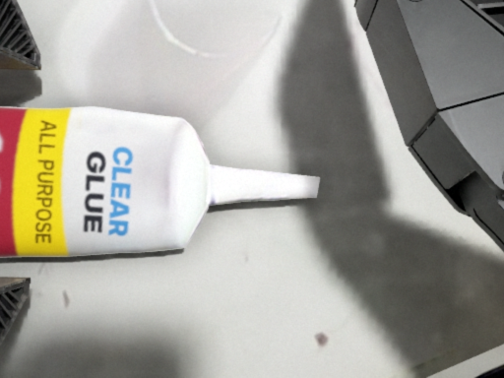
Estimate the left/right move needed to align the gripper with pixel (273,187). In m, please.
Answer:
0.079 m right
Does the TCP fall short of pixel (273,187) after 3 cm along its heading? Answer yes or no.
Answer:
no
